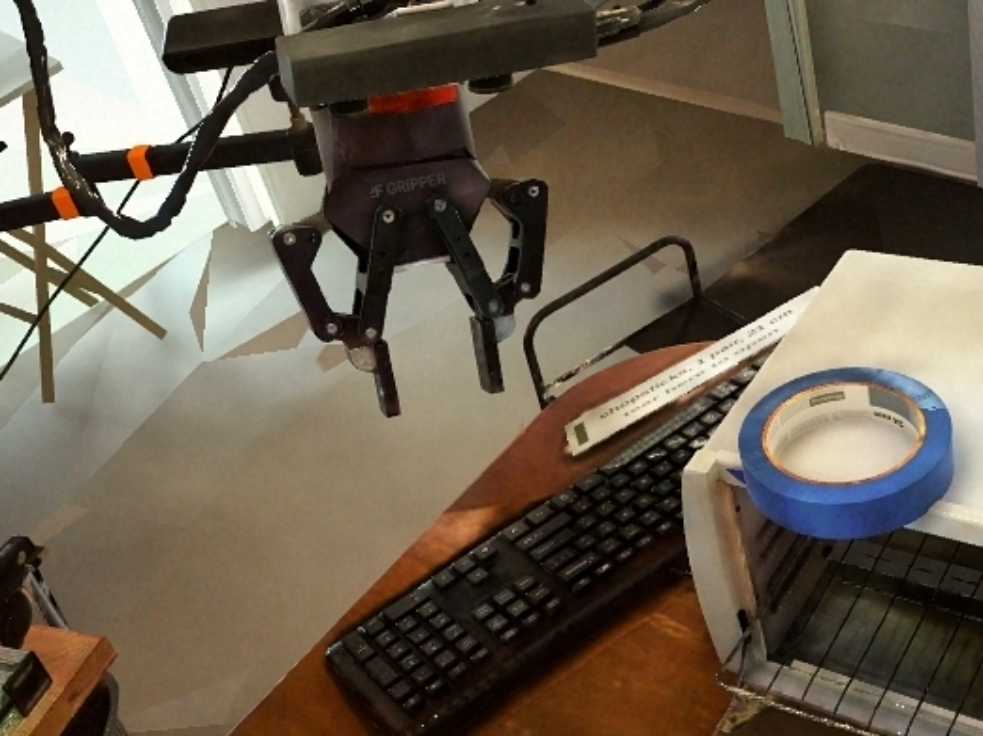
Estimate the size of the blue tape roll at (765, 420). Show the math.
Real size ≈ 10.8 cm
Edge pixels: (740, 453), (954, 453)
Size in the image = 954 - 740 = 214 px
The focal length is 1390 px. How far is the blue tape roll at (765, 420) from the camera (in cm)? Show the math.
Distance = focal length * real size / size in the image = 1390 * 10.8 / 214 = 70.1 cm
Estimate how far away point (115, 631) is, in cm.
234.8
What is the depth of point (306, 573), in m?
2.327
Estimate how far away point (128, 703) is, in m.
2.205
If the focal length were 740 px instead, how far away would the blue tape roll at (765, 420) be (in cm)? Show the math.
Distance = focal length * real size / size in the image = 740 * 10.8 / 214 = 37.3 cm
